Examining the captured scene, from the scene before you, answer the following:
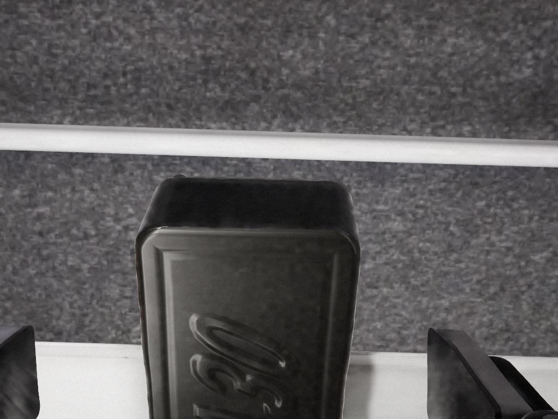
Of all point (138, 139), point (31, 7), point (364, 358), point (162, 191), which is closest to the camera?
point (162, 191)

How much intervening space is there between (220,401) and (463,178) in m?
0.886

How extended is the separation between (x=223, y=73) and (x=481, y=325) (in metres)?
0.618

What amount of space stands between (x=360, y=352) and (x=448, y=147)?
650 mm

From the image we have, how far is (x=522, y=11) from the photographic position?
0.889 m

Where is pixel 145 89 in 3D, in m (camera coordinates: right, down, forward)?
(-0.204, -0.183, 0.925)

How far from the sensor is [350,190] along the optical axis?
978 millimetres

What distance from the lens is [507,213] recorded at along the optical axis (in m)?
0.991

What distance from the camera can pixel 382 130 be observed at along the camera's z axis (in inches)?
37.26

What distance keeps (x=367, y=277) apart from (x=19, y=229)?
23.07 inches

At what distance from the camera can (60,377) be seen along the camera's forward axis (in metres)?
0.191

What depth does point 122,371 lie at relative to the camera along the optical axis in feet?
0.625

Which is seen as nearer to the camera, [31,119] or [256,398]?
[256,398]

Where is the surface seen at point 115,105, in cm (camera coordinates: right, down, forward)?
(-25.3, -16.0, 93.3)

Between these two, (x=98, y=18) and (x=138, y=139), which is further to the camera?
(x=98, y=18)

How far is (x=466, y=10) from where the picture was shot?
0.889 metres

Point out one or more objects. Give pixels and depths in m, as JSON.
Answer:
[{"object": "black whiteboard eraser", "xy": [210, 331], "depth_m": 0.140}]

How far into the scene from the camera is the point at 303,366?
0.144m
